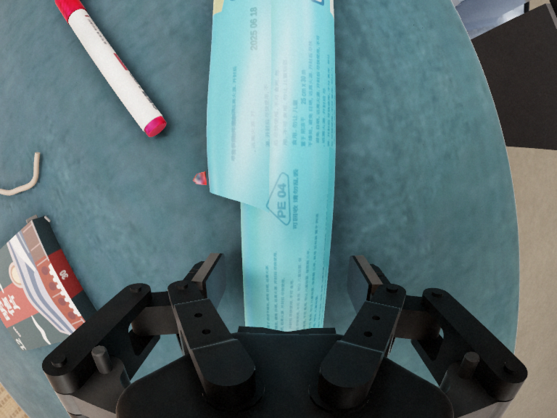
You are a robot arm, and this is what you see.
Along the gripper's forward direction, how far do the fingertips have left to pixel (533, 119)?
a. 9.0 cm b. 13.4 cm
a. 9.0 cm
If we only count the gripper's forward direction, how far is pixel (530, 91) from the fingertips?
a. 8.3 cm b. 4.0 cm
a. 8.3 cm
Tell me the sideways distance I'd have to cover to line up with pixel (533, 119).
a. left: 26.6 cm b. right: 26.6 cm
b. right: 26.6 cm
How far do the arm's fingertips sit from pixel (533, 31)?
a. 52.5 cm b. 30.9 cm
b. 30.9 cm
up or down, gripper frame, gripper line to pixel (533, 119), how far
a. up: 11.5 cm b. down: 11.5 cm
a. up: 11.5 cm
What's the sideways correction so the jaws line up with pixel (530, 91)?
a. left: 25.4 cm b. right: 25.4 cm
b. right: 25.4 cm
